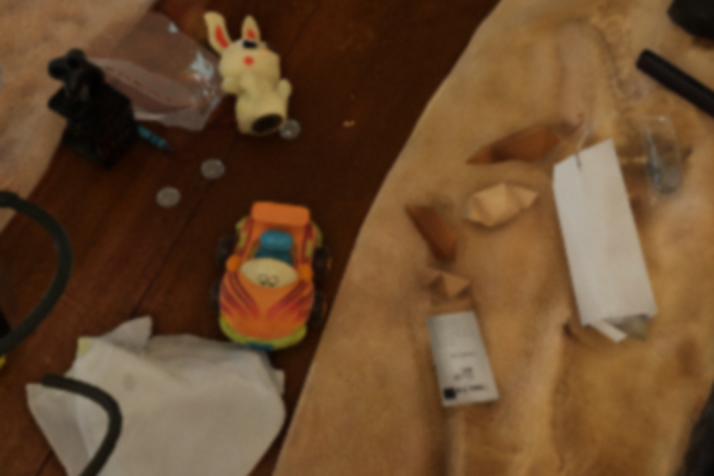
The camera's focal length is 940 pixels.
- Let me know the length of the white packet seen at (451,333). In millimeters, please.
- 82 mm
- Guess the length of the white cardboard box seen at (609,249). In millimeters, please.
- 176 mm
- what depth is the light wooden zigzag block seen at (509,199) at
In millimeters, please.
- 905 mm
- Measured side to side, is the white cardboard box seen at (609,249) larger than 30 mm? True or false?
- True
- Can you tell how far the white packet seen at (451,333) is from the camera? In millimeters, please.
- 840 mm
